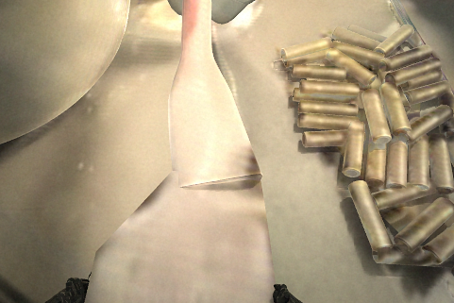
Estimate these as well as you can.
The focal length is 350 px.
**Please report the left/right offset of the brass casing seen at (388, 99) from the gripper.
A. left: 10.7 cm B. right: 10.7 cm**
B.

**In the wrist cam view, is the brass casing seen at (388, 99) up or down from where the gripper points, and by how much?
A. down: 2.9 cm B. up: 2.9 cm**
B.

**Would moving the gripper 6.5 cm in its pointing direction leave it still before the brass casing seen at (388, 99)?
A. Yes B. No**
A.

